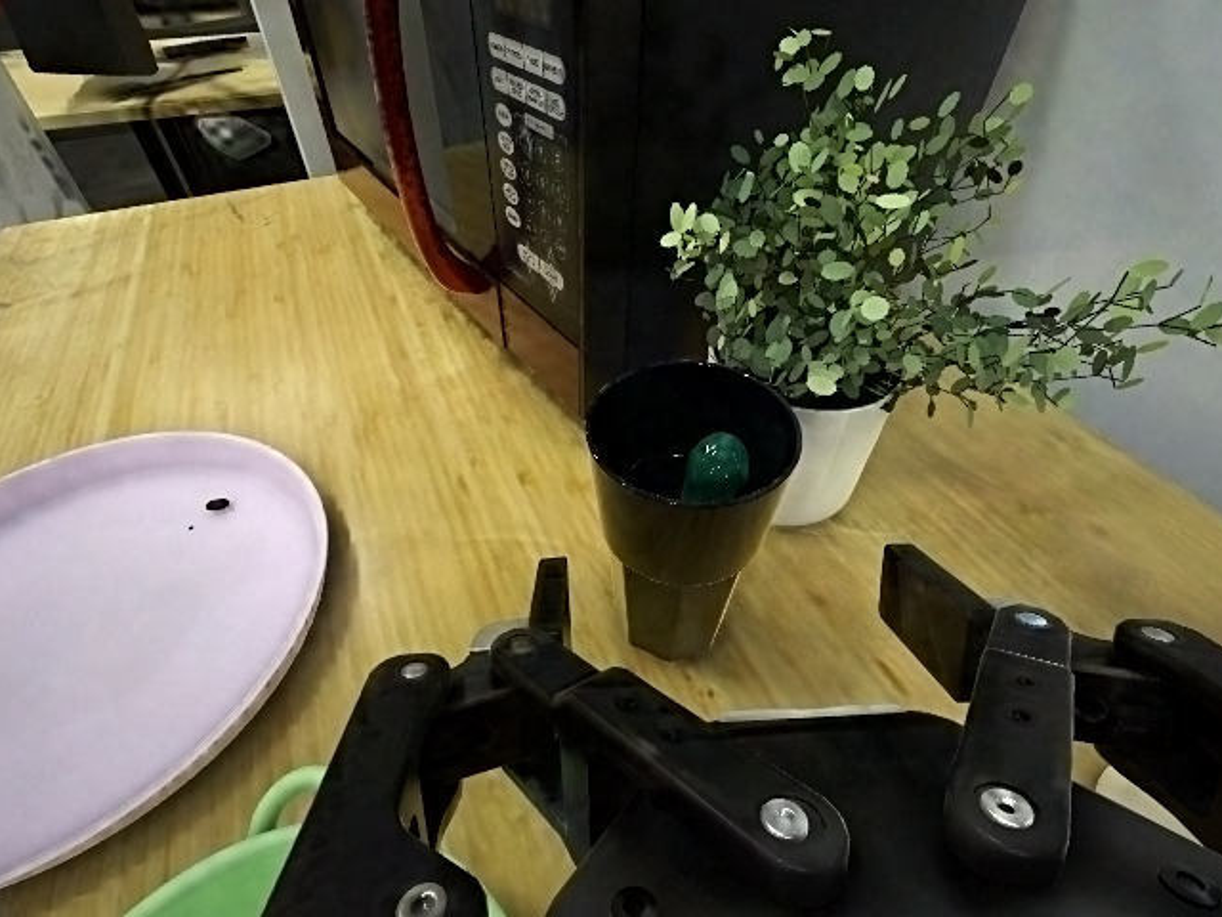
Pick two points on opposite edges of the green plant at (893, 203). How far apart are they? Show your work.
Actual span ≈ 13.7 cm
Edge pixels: (840, 80), (975, 391)
Apparent span = √((975 − 840)² + (391 − 80)²) = 339 px
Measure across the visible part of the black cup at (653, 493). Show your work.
Actual span ≈ 6.9 cm
Edge pixels: (590, 465), (762, 542)
Apparent span = √((762 − 590)² + (542 − 465)²) = 188 px
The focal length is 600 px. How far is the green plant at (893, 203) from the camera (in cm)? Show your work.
Depth = focal length × actual span ÷ apparent span = 600 × 13.7 ÷ 339 = 24.2 cm
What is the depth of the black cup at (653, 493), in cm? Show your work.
Depth = focal length × actual span ÷ apparent span = 600 × 6.9 ÷ 188 = 22.0 cm
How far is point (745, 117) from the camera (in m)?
0.302
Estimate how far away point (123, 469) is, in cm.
37.5
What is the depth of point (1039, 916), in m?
0.063
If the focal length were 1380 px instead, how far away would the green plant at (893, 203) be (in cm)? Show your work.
Depth = focal length × actual span ÷ apparent span = 1380 × 13.7 ÷ 339 = 55.8 cm
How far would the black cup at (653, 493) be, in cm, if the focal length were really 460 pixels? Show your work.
Depth = focal length × actual span ÷ apparent span = 460 × 6.9 ÷ 188 = 16.9 cm
